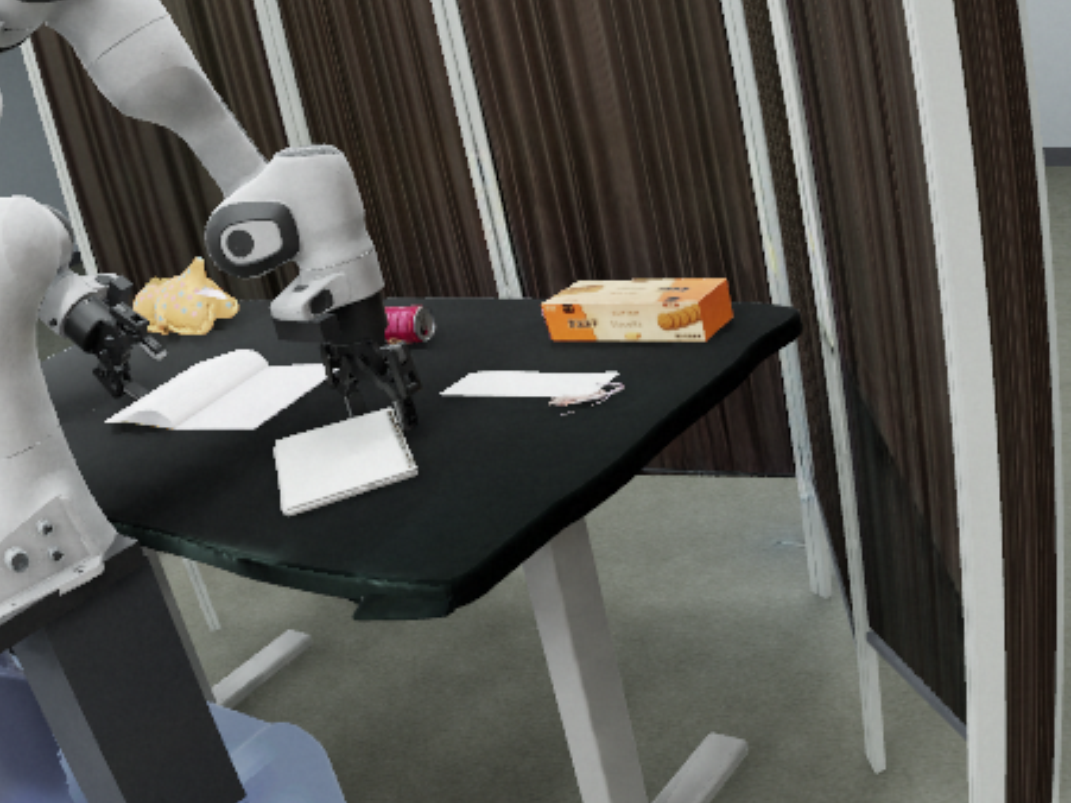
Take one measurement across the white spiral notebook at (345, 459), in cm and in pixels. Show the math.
Physical span ~ 14.9 cm
Edges: (277, 479), (405, 442)
Span in pixels = sqrt((405 - 277)**2 + (479 - 442)**2) = 133 px
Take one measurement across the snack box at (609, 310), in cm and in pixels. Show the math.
Physical span ~ 24.3 cm
Edges: (541, 310), (730, 310)
Span in pixels = 730 - 541 = 189 px
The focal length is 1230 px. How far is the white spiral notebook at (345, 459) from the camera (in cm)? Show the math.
Distance = focal length * physical span / span in pixels = 1230 * 14.9 / 133 = 137.8 cm
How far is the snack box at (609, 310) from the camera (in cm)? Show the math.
Distance = focal length * physical span / span in pixels = 1230 * 24.3 / 189 = 158.1 cm
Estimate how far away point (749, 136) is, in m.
1.90
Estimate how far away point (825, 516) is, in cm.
204.9
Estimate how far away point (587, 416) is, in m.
1.33
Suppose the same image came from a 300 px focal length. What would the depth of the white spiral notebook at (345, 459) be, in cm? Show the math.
Distance = focal length * physical span / span in pixels = 300 * 14.9 / 133 = 33.6 cm
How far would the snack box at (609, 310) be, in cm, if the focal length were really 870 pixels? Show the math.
Distance = focal length * physical span / span in pixels = 870 * 24.3 / 189 = 111.9 cm
